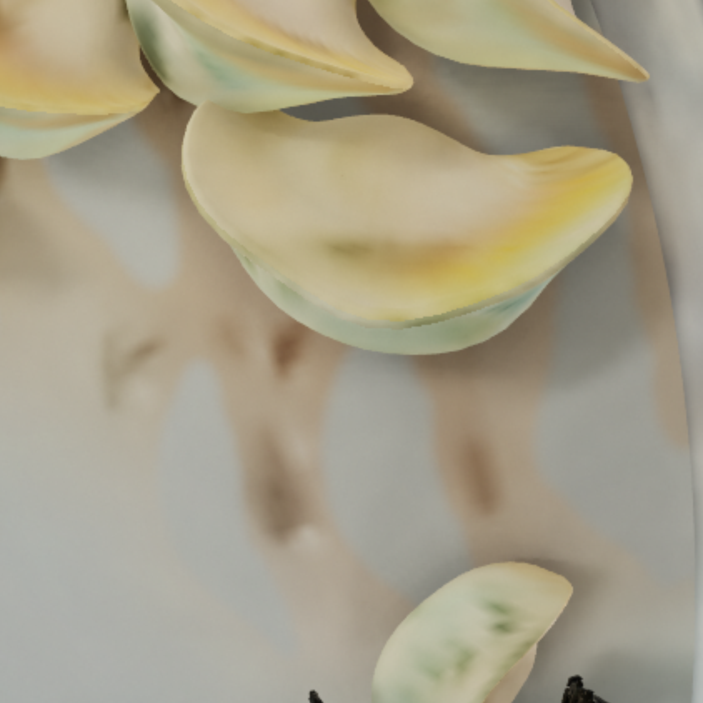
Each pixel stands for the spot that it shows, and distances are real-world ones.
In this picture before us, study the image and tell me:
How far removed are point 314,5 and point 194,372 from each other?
5.8 centimetres

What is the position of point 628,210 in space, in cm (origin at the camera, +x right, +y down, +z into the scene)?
(4.2, -2.3, 8.0)

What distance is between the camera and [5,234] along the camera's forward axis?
0.283 feet

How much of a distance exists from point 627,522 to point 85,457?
0.10 m

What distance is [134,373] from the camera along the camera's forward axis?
91 millimetres

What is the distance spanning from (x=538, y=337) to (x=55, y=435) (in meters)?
0.09

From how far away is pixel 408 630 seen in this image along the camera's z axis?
83 millimetres

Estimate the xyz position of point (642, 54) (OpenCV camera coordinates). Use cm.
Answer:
(4.1, -4.5, 6.8)

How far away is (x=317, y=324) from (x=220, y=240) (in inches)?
1.06

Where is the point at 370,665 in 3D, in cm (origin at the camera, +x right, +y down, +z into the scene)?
(0.3, 6.3, 10.2)

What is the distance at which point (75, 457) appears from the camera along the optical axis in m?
0.10

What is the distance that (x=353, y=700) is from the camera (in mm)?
105

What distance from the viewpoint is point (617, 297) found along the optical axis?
0.08 metres

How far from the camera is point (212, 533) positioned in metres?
0.10

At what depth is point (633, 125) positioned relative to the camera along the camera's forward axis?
0.248ft

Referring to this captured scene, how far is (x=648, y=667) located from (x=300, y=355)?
0.10m

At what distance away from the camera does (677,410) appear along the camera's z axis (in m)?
0.09
